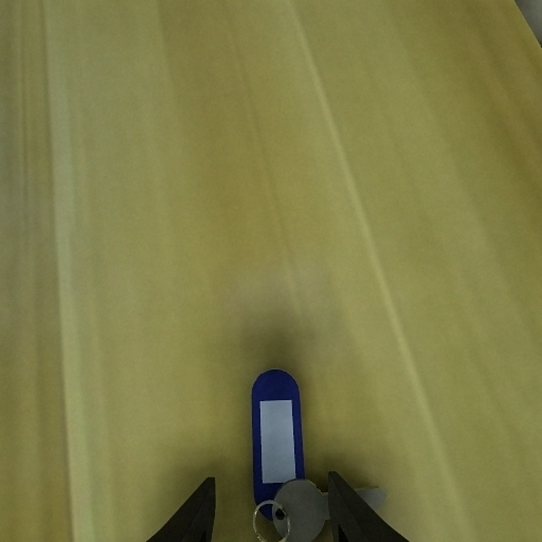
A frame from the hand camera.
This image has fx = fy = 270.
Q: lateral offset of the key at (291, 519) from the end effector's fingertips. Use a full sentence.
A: The lateral offset of the key at (291, 519) from the gripper fingertips is 0.009 m right.
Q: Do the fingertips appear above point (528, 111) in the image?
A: No.
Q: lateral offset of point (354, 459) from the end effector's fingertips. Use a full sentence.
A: The lateral offset of point (354, 459) from the gripper fingertips is 0.038 m right.
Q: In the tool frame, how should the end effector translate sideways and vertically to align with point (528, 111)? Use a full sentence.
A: Aligning the claw with point (528, 111) in the gripper frame takes 0.152 m right and 0.173 m up.
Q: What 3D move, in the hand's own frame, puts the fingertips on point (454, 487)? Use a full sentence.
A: Using the gripper's own axes, the move from the fingertips to point (454, 487) is 0.081 m right, 0.013 m down and 0.016 m forward.
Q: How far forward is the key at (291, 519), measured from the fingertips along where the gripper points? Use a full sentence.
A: Depth-wise, along the approach, the key at (291, 519) lies in front of the fingers by 0.009 m.
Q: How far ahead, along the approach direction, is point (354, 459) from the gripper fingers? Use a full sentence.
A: For the fingertips to be even with point (354, 459), the arm must advance 0.020 m.
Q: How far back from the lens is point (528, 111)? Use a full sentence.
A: Relative to the camera, point (528, 111) sits at a depth of 0.157 m.
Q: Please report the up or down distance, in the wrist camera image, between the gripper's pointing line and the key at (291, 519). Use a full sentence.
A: In the gripper frame, the vertical correction needed to align with the key at (291, 519) is 0.022 m down.
